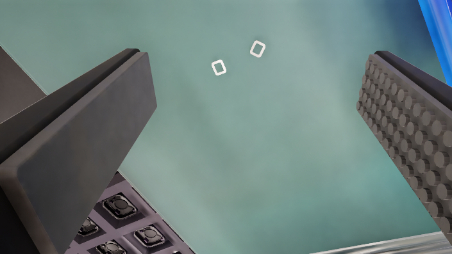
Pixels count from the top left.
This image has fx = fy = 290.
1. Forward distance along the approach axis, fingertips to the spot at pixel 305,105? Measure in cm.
2.6 cm
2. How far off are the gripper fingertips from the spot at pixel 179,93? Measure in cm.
4.8 cm
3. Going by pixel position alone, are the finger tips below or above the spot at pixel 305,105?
above
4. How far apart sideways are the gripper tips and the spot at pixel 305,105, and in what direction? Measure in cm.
2.6 cm right
